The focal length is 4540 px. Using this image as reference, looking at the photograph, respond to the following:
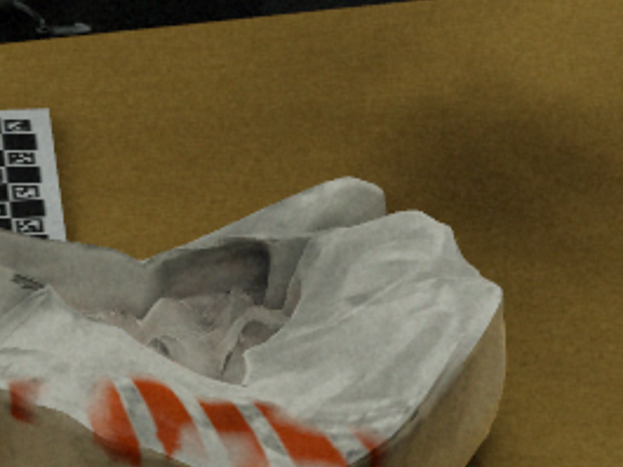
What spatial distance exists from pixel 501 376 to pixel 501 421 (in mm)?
68

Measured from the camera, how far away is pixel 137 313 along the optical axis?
2.467 m

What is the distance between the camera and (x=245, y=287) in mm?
2493

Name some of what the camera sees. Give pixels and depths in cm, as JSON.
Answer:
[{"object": "white plastic bag", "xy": [125, 374], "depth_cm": 227.6}]

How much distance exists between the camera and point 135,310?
246.8cm

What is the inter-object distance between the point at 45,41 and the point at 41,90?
0.067 m

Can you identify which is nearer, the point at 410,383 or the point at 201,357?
the point at 410,383

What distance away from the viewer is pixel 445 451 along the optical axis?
90.32 inches

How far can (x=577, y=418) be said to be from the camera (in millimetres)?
2421

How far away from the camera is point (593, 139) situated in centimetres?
270.0

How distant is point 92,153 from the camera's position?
2.684 meters

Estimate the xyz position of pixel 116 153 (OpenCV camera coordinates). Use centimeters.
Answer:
(-11.5, -4.7, 268.4)

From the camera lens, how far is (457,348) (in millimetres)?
2265

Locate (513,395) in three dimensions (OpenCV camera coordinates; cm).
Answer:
(10.9, 8.7, 244.2)

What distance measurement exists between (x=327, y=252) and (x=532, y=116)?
0.314 meters

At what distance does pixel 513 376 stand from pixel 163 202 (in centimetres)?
27.7
